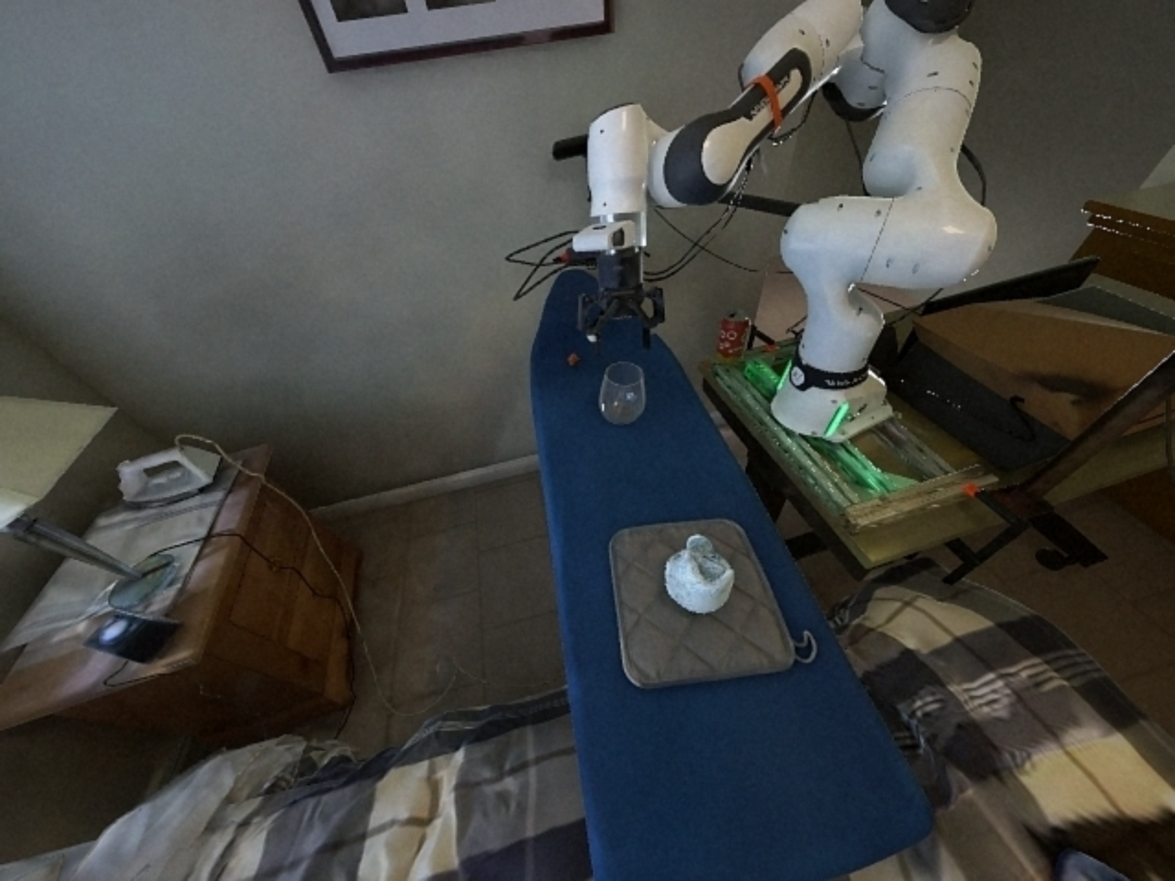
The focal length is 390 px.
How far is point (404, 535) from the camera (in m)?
1.73
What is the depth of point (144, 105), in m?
0.83
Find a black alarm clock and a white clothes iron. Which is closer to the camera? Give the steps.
Black alarm clock: pixel (112, 634), depth ≈ 76.0 cm
White clothes iron: pixel (191, 485), depth ≈ 107.0 cm
Comparison: 76.0 < 107.0
Closer to the camera: black alarm clock
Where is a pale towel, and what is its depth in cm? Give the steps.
Location: (702, 584)
Opposite edges: (675, 601), (721, 556)
Span in pixels = sqrt((721 - 675)^2 + (601 - 556)^2) = 64 px
Real span ≈ 8.1 cm
Depth = focal length * real span / span in pixels = 390 * 8.1 / 64 = 49.4 cm
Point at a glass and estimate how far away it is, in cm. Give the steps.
Location: (630, 388)
Opposite edges: (622, 362), (622, 423)
Span in pixels = 423 - 362 = 61 px
Real span ≈ 11.9 cm
Depth = focal length * real span / span in pixels = 390 * 11.9 / 61 = 76.1 cm
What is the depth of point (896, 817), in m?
0.39
